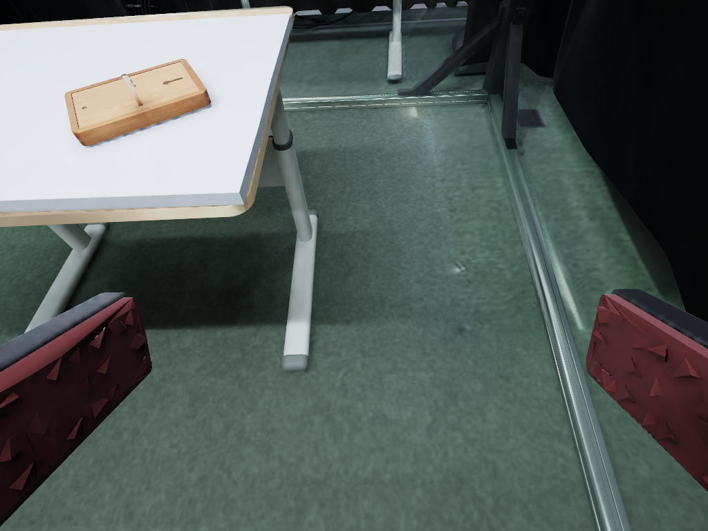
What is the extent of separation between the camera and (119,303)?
0.067 meters

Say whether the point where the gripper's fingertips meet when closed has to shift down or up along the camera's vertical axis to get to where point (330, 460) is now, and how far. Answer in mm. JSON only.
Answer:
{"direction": "down", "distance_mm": 402}

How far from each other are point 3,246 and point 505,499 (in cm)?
162.0

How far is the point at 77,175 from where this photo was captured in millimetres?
429

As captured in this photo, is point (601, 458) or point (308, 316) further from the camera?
point (308, 316)

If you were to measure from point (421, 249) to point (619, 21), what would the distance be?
0.783 meters

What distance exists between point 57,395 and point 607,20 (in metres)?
1.384

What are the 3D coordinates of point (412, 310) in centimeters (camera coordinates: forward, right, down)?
(97.0, 15.7, 12.0)

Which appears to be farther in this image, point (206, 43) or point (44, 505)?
point (44, 505)

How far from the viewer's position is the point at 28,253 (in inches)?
45.92

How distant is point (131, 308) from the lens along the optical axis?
68 millimetres

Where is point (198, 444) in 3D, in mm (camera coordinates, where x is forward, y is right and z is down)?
(799, -346, 398)

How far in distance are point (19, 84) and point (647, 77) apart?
1318 millimetres

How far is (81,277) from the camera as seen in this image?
43.14 inches

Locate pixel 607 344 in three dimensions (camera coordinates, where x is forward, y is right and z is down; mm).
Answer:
(64, 45, 14)

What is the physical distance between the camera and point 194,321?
0.984 metres

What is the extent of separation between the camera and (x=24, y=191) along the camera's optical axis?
417 millimetres

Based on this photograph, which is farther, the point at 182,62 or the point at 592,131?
the point at 592,131

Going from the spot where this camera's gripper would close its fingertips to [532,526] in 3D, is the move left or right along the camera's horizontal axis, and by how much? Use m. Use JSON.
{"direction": "right", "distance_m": 0.336}

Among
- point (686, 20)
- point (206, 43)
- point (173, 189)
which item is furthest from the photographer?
point (686, 20)

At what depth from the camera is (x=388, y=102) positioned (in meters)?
1.538

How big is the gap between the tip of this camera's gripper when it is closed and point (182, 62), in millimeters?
626

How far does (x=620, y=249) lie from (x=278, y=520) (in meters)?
1.127

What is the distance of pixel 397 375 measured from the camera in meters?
0.867

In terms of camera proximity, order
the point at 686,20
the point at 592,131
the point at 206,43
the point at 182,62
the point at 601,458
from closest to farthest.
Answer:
the point at 182,62
the point at 206,43
the point at 601,458
the point at 686,20
the point at 592,131

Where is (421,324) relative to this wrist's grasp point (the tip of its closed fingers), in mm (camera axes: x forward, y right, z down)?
(872, 175, 141)

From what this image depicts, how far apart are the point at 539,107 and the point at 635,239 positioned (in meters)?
0.725
